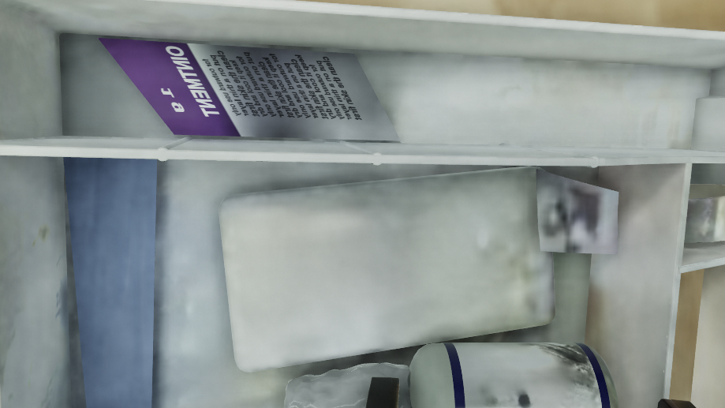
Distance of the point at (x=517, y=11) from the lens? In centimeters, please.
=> 17.6
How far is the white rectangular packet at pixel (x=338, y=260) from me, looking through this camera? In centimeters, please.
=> 16.3
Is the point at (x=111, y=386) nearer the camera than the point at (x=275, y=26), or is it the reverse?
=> point at (x=275, y=26)
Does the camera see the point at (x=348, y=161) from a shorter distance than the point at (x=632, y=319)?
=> yes
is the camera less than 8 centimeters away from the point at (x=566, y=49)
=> no
